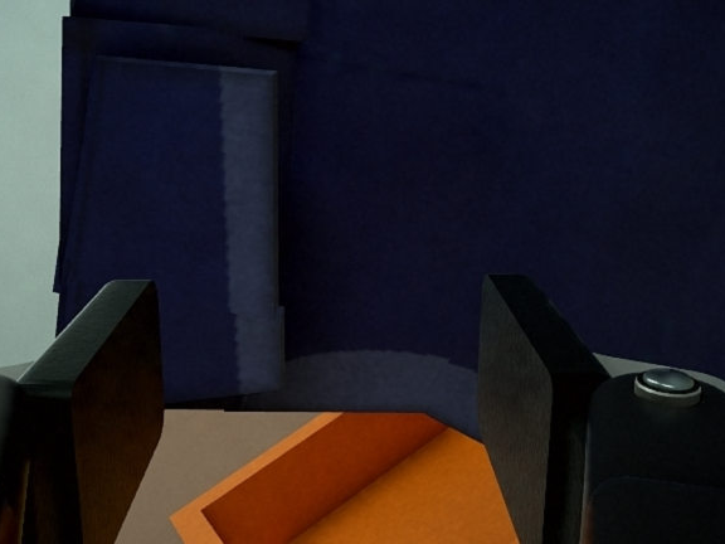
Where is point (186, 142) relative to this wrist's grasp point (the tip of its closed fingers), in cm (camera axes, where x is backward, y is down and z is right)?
(-12.7, -4.7, -4.4)

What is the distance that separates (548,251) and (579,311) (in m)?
0.026

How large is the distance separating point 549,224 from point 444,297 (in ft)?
0.146

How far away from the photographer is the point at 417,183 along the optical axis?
0.294 metres

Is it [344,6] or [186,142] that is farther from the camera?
[344,6]

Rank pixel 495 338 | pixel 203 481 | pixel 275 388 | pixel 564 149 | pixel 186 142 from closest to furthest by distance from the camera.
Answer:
pixel 495 338
pixel 186 142
pixel 275 388
pixel 564 149
pixel 203 481

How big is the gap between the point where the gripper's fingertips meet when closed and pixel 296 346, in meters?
0.202

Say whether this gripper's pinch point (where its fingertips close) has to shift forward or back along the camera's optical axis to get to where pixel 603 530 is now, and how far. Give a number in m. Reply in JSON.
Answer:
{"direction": "back", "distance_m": 0.073}

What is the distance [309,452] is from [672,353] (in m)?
0.411

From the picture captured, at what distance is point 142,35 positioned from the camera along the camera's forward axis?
0.806 ft

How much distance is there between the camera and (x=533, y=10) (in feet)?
0.904

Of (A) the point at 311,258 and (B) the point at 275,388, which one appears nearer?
(B) the point at 275,388

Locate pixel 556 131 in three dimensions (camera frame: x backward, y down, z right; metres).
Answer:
(-0.288, -0.047, 0.065)

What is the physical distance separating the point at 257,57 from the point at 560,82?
0.326 ft

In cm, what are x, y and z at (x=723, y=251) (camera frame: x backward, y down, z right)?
(-30.1, -0.7, 12.5)

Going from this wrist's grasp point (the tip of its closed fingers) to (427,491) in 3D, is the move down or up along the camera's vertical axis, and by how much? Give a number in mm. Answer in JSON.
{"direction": "down", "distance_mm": 159}

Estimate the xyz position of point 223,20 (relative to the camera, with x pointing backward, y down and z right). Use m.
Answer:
(-0.260, -0.077, -0.043)

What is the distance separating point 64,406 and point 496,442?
51mm

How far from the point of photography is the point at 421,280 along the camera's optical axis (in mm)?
306

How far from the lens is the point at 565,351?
8.2 centimetres

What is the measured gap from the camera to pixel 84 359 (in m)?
0.081

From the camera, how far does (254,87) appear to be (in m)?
0.239

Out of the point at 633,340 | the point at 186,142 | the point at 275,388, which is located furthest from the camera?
the point at 633,340

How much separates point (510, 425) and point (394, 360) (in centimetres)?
22.4

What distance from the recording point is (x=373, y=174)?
29.3cm

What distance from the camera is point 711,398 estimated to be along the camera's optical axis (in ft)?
0.223

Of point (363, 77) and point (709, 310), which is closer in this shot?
point (363, 77)
